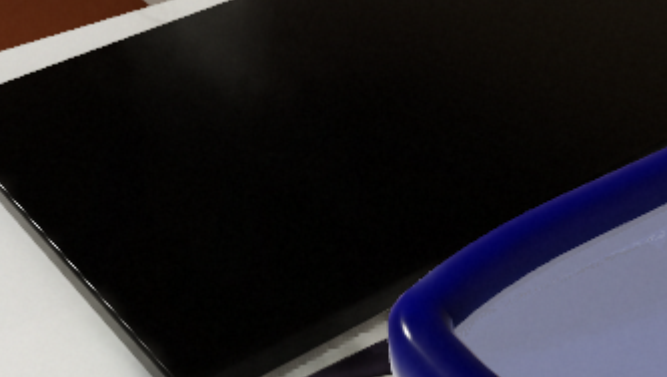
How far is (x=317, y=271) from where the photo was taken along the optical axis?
394 mm

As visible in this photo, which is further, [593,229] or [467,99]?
[467,99]

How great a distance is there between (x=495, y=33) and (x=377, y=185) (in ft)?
0.423

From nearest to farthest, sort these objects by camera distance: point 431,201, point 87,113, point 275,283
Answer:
point 275,283
point 431,201
point 87,113

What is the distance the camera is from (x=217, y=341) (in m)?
0.368

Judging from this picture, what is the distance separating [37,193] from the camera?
1.462 ft

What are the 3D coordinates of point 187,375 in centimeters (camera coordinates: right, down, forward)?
(-4.4, 5.6, 35.6)

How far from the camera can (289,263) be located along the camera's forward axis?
39.9 cm

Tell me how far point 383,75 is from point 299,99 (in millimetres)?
39

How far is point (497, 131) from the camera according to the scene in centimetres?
45.9

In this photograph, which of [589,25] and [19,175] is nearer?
[19,175]

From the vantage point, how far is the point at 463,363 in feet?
0.823

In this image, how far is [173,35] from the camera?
553 millimetres

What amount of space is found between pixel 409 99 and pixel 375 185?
64 mm

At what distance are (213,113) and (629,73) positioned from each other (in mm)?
170

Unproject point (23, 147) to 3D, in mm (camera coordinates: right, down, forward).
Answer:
(-127, -16, 476)

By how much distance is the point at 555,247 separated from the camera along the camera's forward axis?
0.944 ft
